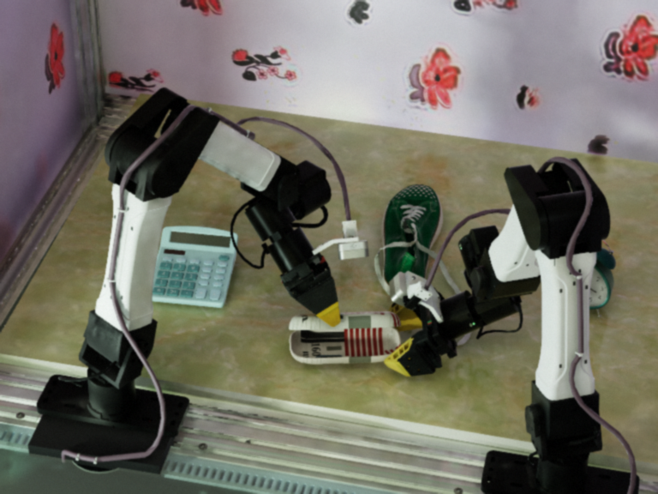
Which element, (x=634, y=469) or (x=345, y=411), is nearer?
(x=634, y=469)

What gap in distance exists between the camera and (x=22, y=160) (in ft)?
8.219

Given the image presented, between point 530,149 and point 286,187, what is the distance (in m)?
0.668

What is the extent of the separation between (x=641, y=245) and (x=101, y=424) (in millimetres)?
908

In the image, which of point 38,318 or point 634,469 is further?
point 38,318

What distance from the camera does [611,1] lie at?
2.442 meters

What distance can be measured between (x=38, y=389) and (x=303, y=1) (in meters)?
0.818

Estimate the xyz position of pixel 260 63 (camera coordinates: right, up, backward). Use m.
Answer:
(-0.118, 0.318, -2.657)

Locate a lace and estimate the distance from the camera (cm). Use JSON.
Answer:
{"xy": [378, 274], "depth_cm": 235.0}

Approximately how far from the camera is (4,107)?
7.867 feet

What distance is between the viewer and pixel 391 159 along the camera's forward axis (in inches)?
102.32

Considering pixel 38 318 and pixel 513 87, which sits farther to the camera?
pixel 513 87

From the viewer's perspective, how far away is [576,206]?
1.815m

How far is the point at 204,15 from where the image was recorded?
2.624 m

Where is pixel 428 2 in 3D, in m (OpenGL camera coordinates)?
(0.164, 0.401, -2.514)

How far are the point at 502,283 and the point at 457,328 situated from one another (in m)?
0.138

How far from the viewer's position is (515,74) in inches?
100.79

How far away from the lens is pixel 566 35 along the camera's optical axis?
2.496 metres
